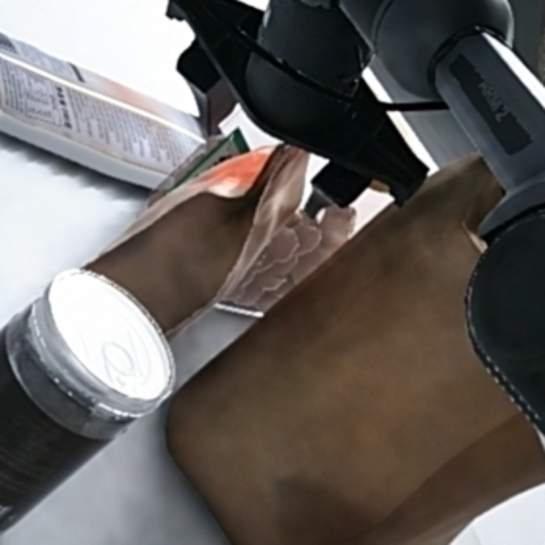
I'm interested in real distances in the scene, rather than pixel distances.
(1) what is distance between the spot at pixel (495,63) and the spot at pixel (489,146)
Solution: 0.039 m
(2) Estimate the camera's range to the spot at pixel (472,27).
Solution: 0.717 m
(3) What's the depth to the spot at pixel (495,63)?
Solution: 0.702 m
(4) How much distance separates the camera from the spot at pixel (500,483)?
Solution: 0.994 m
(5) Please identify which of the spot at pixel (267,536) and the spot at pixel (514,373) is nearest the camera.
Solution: The spot at pixel (514,373)
